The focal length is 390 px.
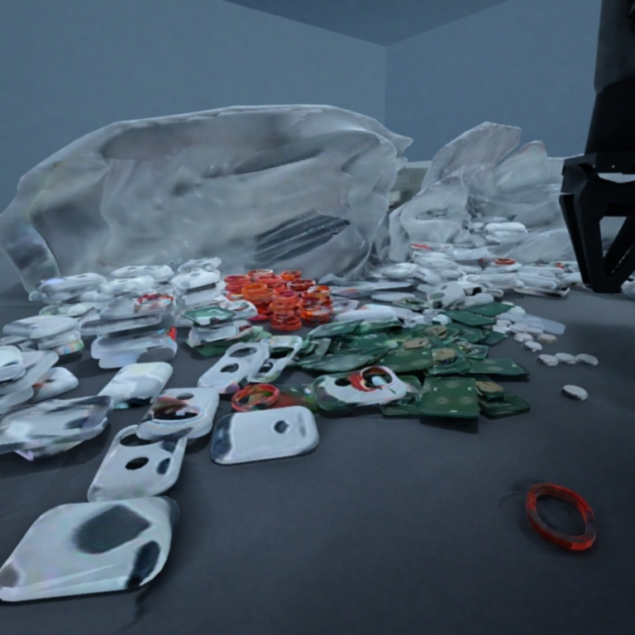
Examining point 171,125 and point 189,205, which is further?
point 189,205

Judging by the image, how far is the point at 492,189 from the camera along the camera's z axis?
68.3cm

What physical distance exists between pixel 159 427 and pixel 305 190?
0.35 m

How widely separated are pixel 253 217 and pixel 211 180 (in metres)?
0.09

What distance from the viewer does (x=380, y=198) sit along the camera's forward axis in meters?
0.50

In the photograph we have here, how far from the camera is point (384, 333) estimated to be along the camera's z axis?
31.3 cm

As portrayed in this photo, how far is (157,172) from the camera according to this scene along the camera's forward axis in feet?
1.53

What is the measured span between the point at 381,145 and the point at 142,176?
0.28m

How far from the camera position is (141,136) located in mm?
417

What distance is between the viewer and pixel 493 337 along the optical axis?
1.022ft

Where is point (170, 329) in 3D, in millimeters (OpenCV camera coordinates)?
(-113, 9, 298)

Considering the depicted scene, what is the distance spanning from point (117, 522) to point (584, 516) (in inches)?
6.80

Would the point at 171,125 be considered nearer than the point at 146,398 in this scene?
No

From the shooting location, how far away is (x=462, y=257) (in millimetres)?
558

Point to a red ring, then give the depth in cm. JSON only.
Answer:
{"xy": [238, 405], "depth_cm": 21.6}

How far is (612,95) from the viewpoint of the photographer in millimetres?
264

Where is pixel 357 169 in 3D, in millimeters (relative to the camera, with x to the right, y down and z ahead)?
(49, -180, 466)

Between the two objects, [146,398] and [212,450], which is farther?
[146,398]
